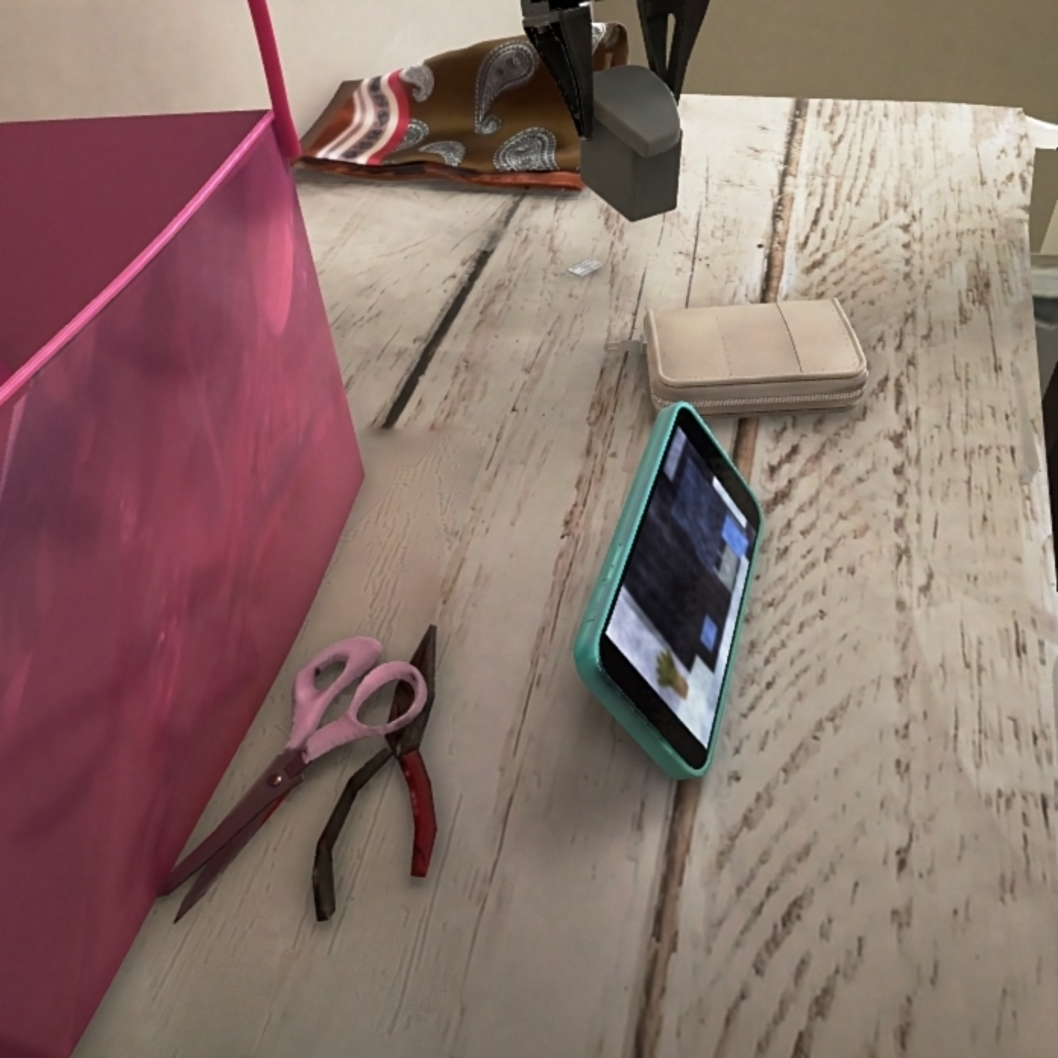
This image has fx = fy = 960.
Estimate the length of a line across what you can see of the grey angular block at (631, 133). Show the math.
Physical size ≈ 10.1 cm
Opposite edges: (625, 216), (637, 65)
Apparent size = √((637 - 625)² + (216 - 65)²) = 151 px
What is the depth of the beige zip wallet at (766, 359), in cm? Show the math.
Physical size ≈ 11.5 cm
Opposite edges: (648, 367), (863, 353)
Apparent size = √((863 - 648)² + (367 - 353)²) = 215 px
Distance from the camera = focal length · physical size / apparent size = 960 · 11.5 / 215 = 51.3 cm
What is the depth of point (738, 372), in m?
0.51
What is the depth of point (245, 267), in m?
0.37
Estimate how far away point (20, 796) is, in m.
0.28
